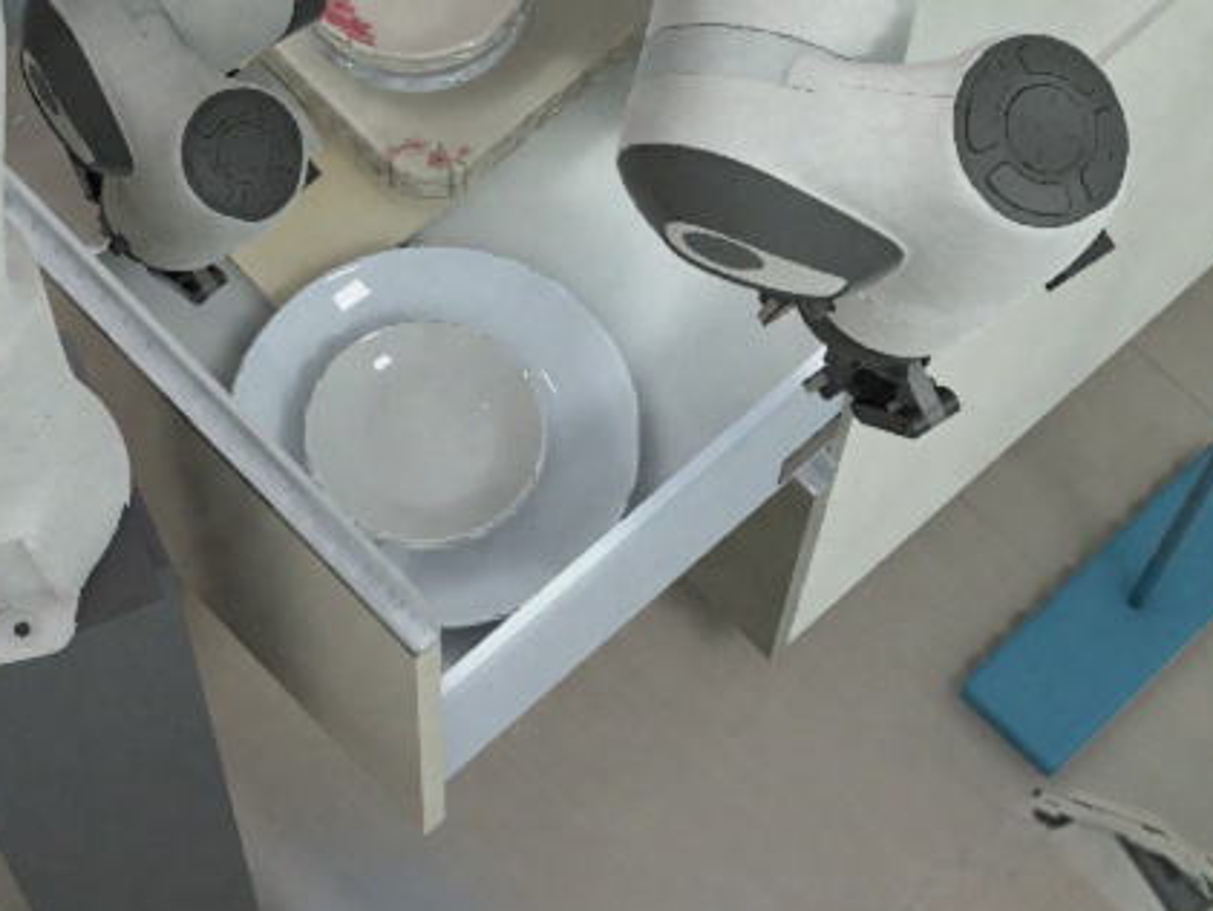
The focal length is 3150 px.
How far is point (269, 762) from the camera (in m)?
2.445
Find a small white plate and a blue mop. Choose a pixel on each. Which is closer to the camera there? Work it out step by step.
Small white plate: pixel (390, 425), depth: about 198.4 cm
Blue mop: pixel (1104, 627), depth: about 245.6 cm
Comparison: 198.4 < 245.6
Closer to the camera: small white plate
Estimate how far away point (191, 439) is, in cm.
169.6
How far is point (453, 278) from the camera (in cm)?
202.2
